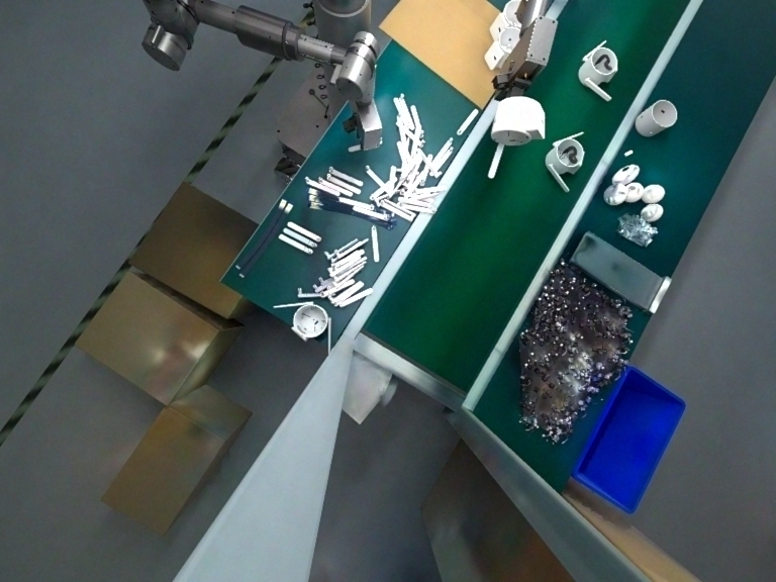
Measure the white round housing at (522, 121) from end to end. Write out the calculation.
Real size ~ 9.7 cm
Opposite edges: (494, 121), (544, 121)
Size in pixels = 544 - 494 = 50 px
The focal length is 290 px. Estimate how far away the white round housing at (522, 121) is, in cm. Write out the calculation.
Depth = focal length * real size / size in pixels = 290 * 9.7 / 50 = 56.3 cm
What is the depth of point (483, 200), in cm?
90.7
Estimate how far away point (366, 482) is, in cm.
150.7
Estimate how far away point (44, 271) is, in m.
1.42
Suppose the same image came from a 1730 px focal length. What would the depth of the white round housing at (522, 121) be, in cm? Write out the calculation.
Depth = focal length * real size / size in pixels = 1730 * 9.7 / 50 = 335.6 cm
